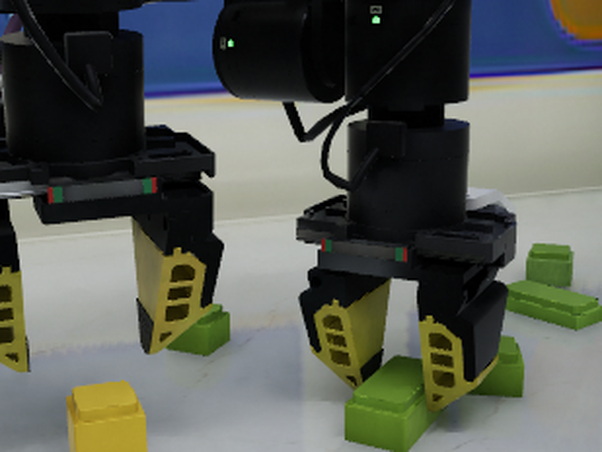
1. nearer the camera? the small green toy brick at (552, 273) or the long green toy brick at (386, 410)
long green toy brick
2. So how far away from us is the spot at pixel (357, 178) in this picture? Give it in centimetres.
41.6
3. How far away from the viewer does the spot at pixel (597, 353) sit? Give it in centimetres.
57.3
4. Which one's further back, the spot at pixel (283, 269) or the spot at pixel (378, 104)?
spot at pixel (283, 269)
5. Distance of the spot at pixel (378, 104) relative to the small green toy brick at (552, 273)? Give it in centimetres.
33.0
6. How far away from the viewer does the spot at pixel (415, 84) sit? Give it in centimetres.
41.4
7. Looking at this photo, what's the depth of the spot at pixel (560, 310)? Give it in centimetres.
61.9
